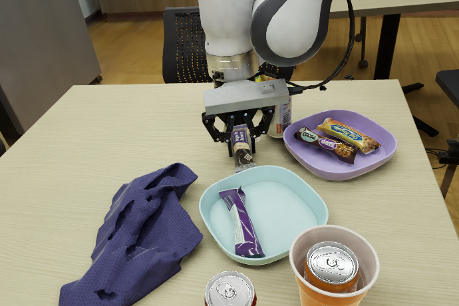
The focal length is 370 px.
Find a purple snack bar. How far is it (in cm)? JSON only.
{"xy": [237, 209], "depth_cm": 58.0}
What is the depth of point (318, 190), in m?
0.641
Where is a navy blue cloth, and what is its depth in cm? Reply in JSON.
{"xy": [145, 214], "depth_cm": 58.4}
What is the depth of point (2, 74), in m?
1.967
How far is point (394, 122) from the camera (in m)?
0.763
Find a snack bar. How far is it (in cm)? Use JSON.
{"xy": [308, 137], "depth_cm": 71.4}
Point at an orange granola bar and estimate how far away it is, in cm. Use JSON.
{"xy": [343, 130], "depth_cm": 71.7}
